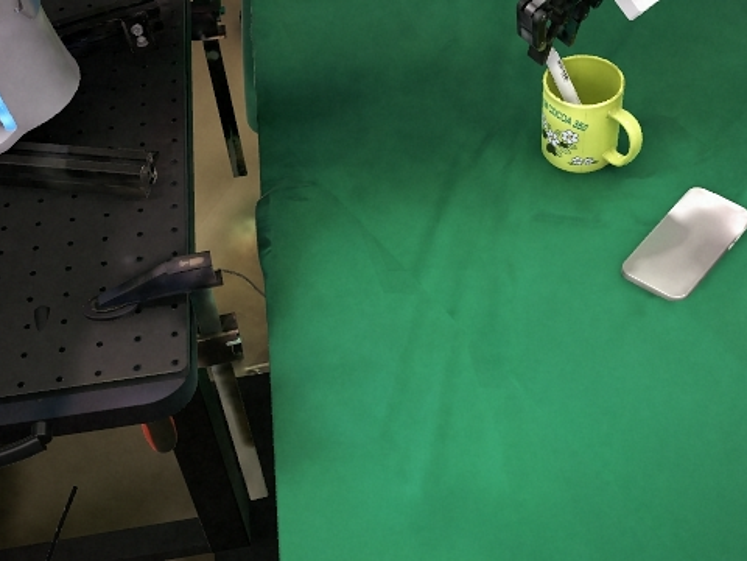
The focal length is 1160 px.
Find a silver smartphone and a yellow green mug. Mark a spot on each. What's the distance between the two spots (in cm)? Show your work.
Silver smartphone: pixel (663, 270), depth ≈ 115.7 cm
Yellow green mug: pixel (601, 89), depth ≈ 127.2 cm
Difference in the image plane ≈ 20.4 cm
Depth difference = 127.2 - 115.7 = 11.5 cm
Total distance = √(difference in the image plane² + depth difference²) = √(20.4² + 11.5²) = 23.4 cm
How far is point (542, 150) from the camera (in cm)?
128.7
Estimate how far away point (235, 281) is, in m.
2.167
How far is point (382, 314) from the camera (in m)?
1.142
